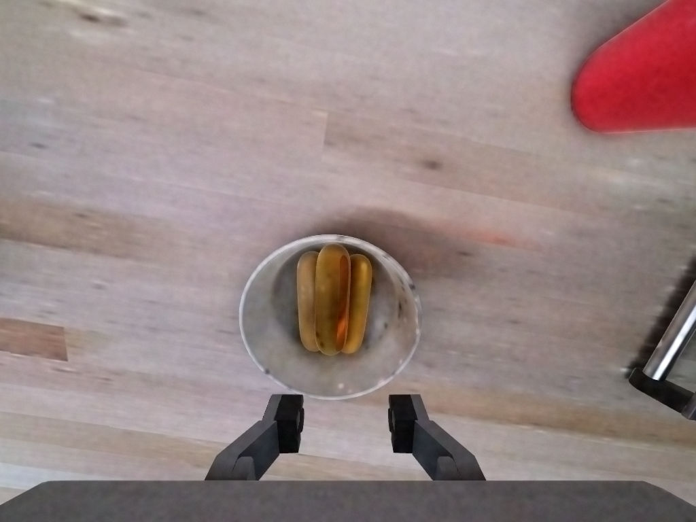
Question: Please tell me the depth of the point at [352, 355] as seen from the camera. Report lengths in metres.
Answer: 0.208m from the camera.

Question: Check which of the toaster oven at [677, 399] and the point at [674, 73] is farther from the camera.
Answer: The toaster oven at [677, 399] is further.

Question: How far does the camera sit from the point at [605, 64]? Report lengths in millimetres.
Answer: The camera is 147mm from the point at [605, 64].

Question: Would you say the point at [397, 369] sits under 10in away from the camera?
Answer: yep

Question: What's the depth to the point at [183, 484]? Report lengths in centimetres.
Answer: Looks like 8.1cm.

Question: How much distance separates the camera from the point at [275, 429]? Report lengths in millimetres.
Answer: Looks like 113mm.

